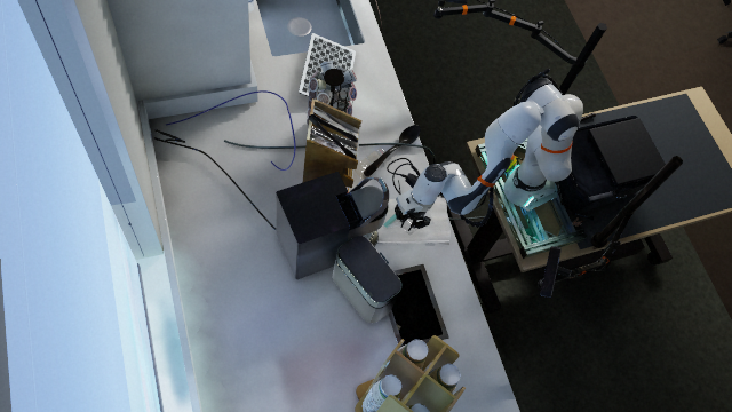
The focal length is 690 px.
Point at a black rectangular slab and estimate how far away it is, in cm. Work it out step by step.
Location: (636, 152)
Edges: (613, 123), (642, 179)
Size in the image = √((642 − 613)² + (179 − 123)²) = 63 px
Real size ≈ 26.1 cm
Distance = focal length × real size / size in the image = 690 × 26.1 / 63 = 285.9 cm
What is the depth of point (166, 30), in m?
2.274
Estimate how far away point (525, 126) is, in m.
2.125
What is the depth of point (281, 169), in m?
2.595
